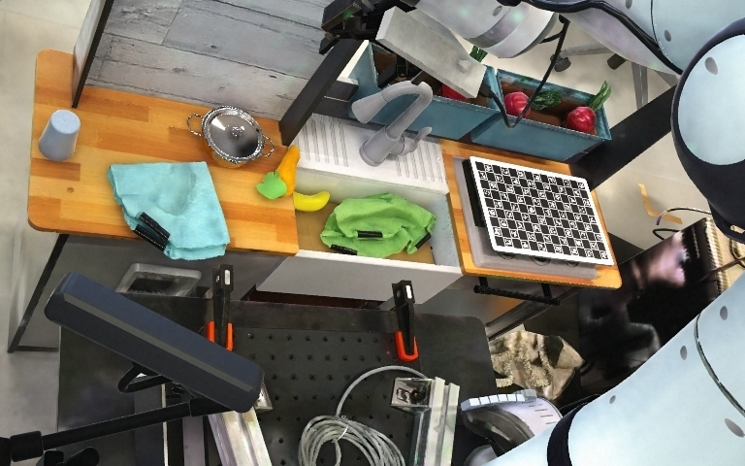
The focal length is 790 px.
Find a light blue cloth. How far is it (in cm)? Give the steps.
Pixel: (152, 195)
Endpoints: (155, 163), (186, 260)
Size in the image = √((186 - 155)² + (260 - 163)²) = 102 px
True size ≈ 15.6 cm
Distance = focal length · true size / size in the image = 790 · 15.6 / 102 = 120.8 cm
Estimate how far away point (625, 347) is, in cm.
210.2
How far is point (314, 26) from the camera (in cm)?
113.9
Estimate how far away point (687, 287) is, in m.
1.981
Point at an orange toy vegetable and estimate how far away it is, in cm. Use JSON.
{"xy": [283, 185], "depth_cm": 122.9}
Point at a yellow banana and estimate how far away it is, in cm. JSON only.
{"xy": [306, 206], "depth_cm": 137.6}
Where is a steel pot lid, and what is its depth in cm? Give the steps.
Pixel: (222, 127)
Endpoints: (211, 112), (257, 158)
Size in the image = √((257 - 211)² + (158 - 112)²) = 65 px
True size ≈ 10.0 cm
Distance = focal length · true size / size in the image = 790 · 10.0 / 65 = 121.5 cm
